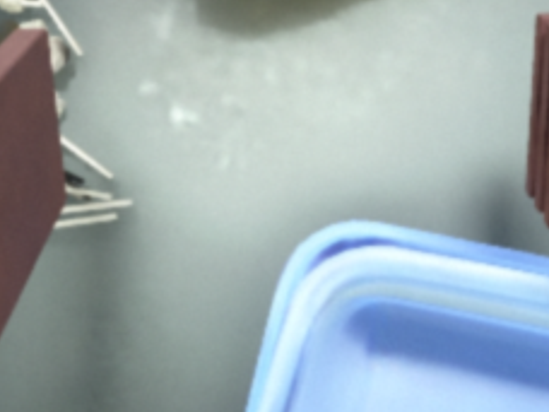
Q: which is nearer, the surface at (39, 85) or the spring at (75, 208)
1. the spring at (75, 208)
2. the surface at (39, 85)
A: 2.
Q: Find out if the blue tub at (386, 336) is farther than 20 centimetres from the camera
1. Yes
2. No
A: 2.
